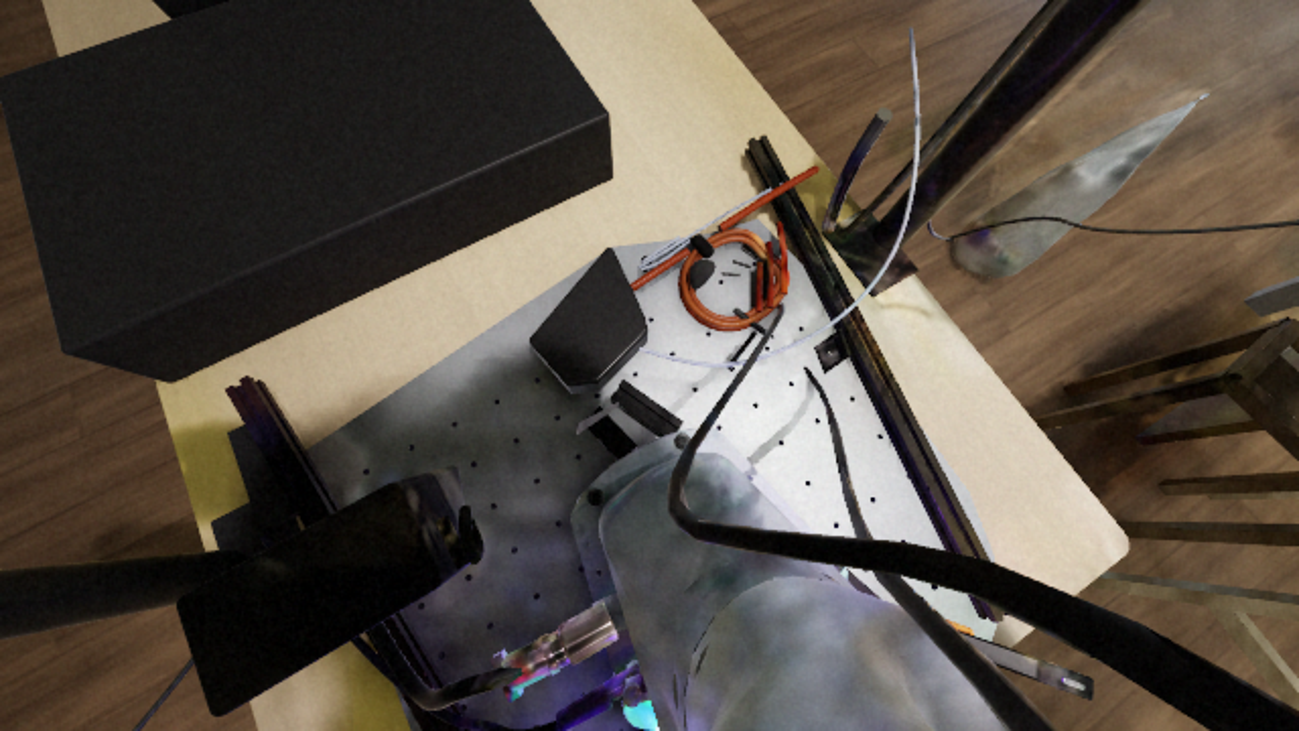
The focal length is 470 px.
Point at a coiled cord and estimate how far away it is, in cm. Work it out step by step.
Pixel: (693, 303)
Opposite edges: (722, 223), (773, 309)
Size in pixels = sqrt((773 - 722)^2 + (309 - 223)^2) = 100 px
Actual size ≈ 9.6 cm
Distance = focal length * actual size / size in pixels = 470 * 9.6 / 100 = 45.1 cm
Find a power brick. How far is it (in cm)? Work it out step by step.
Pixel: (603, 299)
Opposite edges: (552, 373), (632, 288)
Size in pixels = sqrt((632 - 552)^2 + (373 - 288)^2) = 117 px
Actual size ≈ 10.3 cm
Distance = focal length * actual size / size in pixels = 470 * 10.3 / 117 = 41.4 cm
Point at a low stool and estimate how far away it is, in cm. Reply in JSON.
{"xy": [1275, 382], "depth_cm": 77.8}
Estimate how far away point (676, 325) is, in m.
0.443
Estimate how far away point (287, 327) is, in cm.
43.7
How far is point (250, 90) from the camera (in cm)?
41.7
